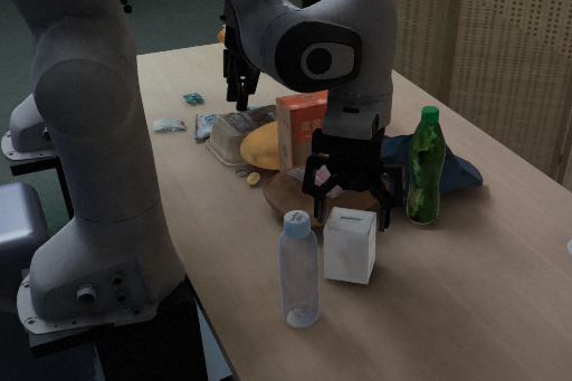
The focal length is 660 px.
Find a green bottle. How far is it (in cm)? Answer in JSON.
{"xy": [427, 145], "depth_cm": 103.1}
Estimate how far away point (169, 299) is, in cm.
91.2
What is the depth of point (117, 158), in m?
0.784
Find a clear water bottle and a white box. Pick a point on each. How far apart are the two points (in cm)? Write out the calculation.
Clear water bottle: pixel (294, 311), depth: about 87.6 cm
White box: pixel (343, 229), depth: about 93.9 cm
Offset across the image: about 12.2 cm
Depth offset = 93.9 - 87.6 = 6.3 cm
Straight-line distance = sqrt(offset across the image^2 + depth offset^2) = sqrt(12.2^2 + 6.3^2) = 13.7 cm
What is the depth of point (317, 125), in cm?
113.6
